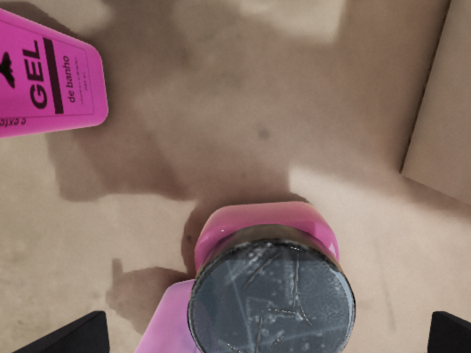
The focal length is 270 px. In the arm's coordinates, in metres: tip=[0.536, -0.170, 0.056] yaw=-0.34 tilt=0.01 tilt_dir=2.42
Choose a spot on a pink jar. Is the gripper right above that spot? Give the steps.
Pink jar: pixel (240, 217)
Where the gripper would land: (259, 191)
Offset right in the picture ~ -0.013 m
Offset up in the picture ~ -0.008 m
Picture right, in the arm's axes = (cos(yaw), sin(yaw)) = (cos(-0.34), sin(-0.34)) = (0.943, -0.333)
Picture up, in the arm's axes = (-sin(yaw), cos(yaw)) = (0.333, 0.943)
Move = offset right * picture right + offset up * picture up = -0.013 * (0.943, -0.333) + (-0.008) * (0.333, 0.943) = (-0.015, -0.003) m
New position = tip + move = (0.536, -0.170) + (-0.015, -0.003) = (0.521, -0.173) m
Length of the move = sqrt((-0.015)**2 + (-0.003)**2) = 0.015 m
Lined up (within 0.02 m)? 0.015 < 0.02, so yes
